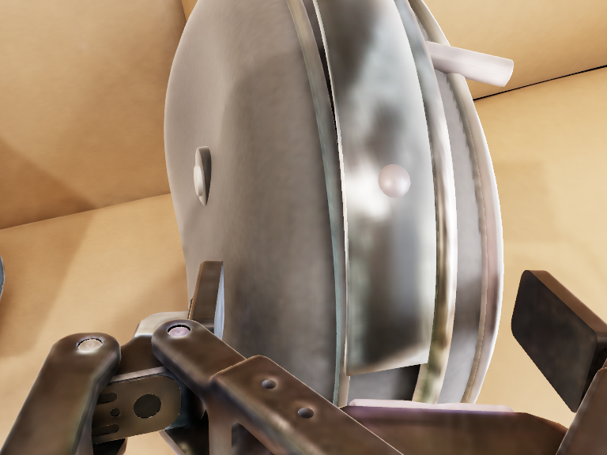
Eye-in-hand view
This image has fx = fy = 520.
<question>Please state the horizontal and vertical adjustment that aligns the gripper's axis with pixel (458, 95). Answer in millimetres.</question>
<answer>right 25 mm, up 56 mm</answer>
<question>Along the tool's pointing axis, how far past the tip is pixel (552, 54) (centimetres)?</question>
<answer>about 25.5 cm</answer>
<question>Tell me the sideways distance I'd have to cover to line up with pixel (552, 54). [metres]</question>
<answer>right 0.175 m</answer>
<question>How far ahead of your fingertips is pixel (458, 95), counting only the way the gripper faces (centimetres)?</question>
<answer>about 0.7 cm</answer>
